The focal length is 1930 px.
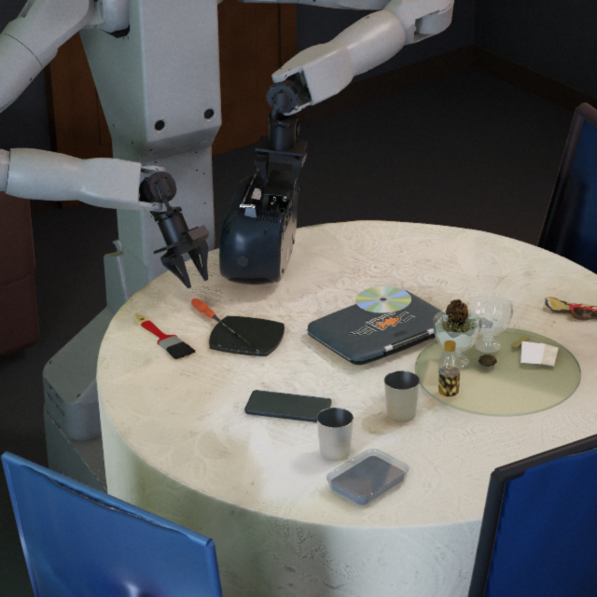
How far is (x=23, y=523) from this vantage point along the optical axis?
3388 mm

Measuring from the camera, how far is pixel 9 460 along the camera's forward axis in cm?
330.4

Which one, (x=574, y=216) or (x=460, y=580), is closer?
(x=460, y=580)

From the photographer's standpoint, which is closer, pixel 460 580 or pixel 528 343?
pixel 460 580

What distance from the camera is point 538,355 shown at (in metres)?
3.971

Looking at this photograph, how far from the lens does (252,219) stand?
4142mm

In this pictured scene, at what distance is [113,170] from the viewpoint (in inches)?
159.76

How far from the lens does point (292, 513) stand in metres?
3.535

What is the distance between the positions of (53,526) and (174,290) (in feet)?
3.400

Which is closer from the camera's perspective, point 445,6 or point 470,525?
point 470,525

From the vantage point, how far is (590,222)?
14.922 ft

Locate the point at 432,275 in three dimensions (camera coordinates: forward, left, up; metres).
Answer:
(4.299, -0.298, 0.051)

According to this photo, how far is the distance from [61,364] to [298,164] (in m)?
1.078

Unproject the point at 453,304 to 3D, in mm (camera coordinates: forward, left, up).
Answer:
(3912, -314, -12)

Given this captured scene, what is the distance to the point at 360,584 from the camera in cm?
356.1

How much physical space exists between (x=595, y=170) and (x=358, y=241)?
0.585 m

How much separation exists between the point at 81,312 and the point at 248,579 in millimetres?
2311
